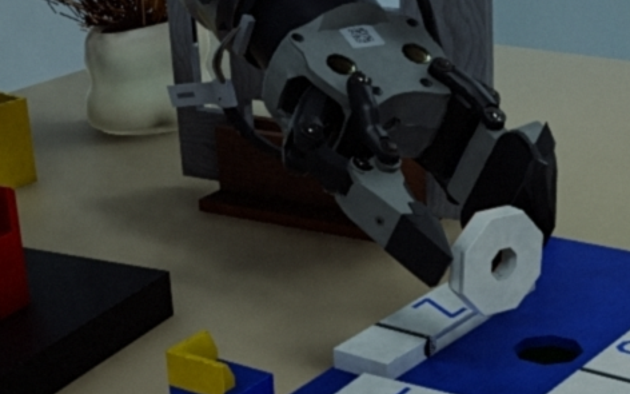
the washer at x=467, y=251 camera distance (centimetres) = 56.3
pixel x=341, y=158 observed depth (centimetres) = 59.0
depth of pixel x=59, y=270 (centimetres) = 81.5
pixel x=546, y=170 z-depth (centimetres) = 58.1
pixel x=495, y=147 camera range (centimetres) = 60.6
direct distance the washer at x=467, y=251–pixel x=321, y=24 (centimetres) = 12.2
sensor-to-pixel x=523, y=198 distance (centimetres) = 59.4
